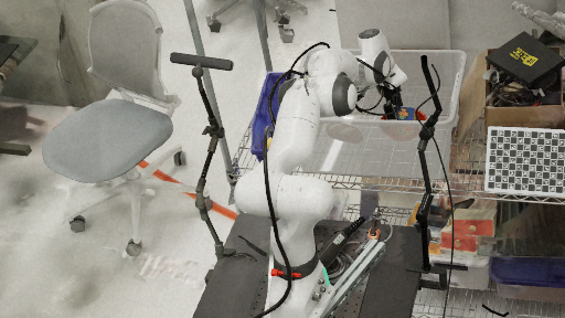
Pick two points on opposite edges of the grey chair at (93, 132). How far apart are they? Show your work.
True size ~ 53.9 cm
Opposite edges: (44, 141), (170, 119)
Size in pixels = sqrt((170 - 44)**2 + (141 - 119)**2) = 128 px
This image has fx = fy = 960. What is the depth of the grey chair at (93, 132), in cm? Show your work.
Distance from the camera = focal length * true size / size in pixels = 960 * 53.9 / 128 = 404.2 cm
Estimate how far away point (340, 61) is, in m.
2.611
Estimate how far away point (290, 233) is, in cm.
241.6
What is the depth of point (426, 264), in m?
2.662
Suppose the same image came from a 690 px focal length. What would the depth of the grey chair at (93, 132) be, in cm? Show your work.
Distance from the camera = focal length * true size / size in pixels = 690 * 53.9 / 128 = 290.6 cm
